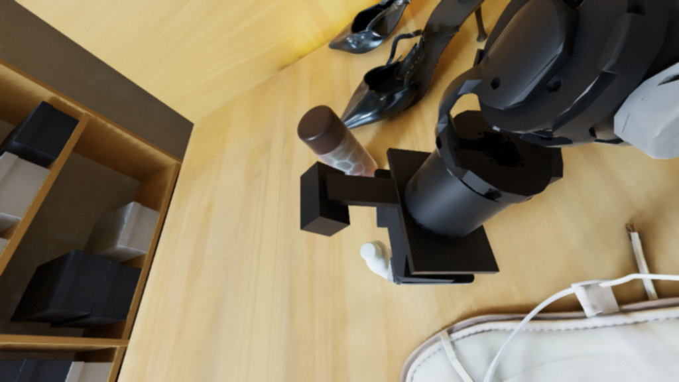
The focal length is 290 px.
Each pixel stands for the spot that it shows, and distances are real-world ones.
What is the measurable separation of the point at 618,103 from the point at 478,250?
131 millimetres

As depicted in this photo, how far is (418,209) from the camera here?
0.20 metres

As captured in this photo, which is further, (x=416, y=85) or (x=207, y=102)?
(x=207, y=102)

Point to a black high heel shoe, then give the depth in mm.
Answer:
(383, 91), 450 mm

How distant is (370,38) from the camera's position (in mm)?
493

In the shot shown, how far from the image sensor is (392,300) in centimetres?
30.7

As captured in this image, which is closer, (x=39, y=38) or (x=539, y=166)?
(x=539, y=166)

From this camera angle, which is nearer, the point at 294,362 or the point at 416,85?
the point at 294,362

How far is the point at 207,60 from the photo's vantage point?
65.3cm

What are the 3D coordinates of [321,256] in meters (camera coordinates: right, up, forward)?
(-0.024, -0.087, 0.380)

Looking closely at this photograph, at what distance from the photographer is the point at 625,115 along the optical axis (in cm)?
9.5

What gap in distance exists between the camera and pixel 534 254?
261mm

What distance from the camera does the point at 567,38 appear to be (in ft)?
0.31

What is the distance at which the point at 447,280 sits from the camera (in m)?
0.21

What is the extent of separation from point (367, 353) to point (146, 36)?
72.2 centimetres

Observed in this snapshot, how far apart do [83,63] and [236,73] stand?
1422 millimetres

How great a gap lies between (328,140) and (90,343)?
1.16m

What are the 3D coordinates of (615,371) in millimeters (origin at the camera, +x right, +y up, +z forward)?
(188, -123, 195)
